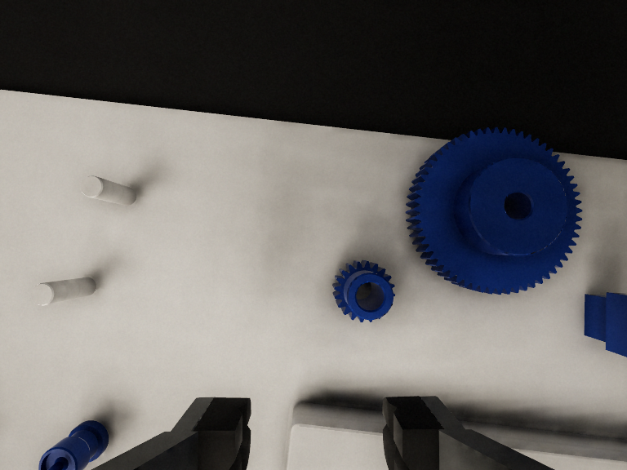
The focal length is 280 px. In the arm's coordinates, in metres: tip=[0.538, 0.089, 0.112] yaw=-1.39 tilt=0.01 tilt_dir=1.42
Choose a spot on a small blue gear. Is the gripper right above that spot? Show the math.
Small blue gear: at (379, 299)
Where the gripper would land: (315, 373)
Gap right in the image ≈ 0.022 m
Gap up in the image ≈ 0.032 m
Image right, in the arm's axes = (cos(yaw), sin(yaw)) = (cos(-1.39), sin(-1.39)) = (0.180, -0.984)
Image up, in the arm's axes = (-sin(yaw), cos(yaw)) = (0.984, 0.180)
Move = gap right × image right + gap up × image up = 0.022 × (0.180, -0.984) + 0.032 × (0.984, 0.180) = (0.035, -0.016) m
Goal = tip + move = (0.538, 0.089) + (0.035, -0.016) = (0.573, 0.073) m
Length of the move = √(0.035² + (-0.016)²) = 0.038 m
Lined up (within 0.02 m)? 0.038 ≥ 0.02, so no
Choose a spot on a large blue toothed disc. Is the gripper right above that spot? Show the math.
Large blue toothed disc: at (470, 220)
Where the gripper would land: (315, 373)
Gap right in the image ≈ 0.052 m
Gap up in the image ≈ 0.059 m
Image right, in the arm's axes = (cos(yaw), sin(yaw)) = (cos(-1.39), sin(-1.39)) = (0.180, -0.984)
Image up, in the arm's axes = (-sin(yaw), cos(yaw)) = (0.984, 0.180)
Move = gap right × image right + gap up × image up = 0.052 × (0.180, -0.984) + 0.059 × (0.984, 0.180) = (0.067, -0.041) m
Goal = tip + move = (0.538, 0.089) + (0.067, -0.041) = (0.605, 0.048) m
Length of the move = √(0.067² + (-0.041)²) = 0.079 m
Lined up (within 0.02 m)? 0.079 ≥ 0.02, so no
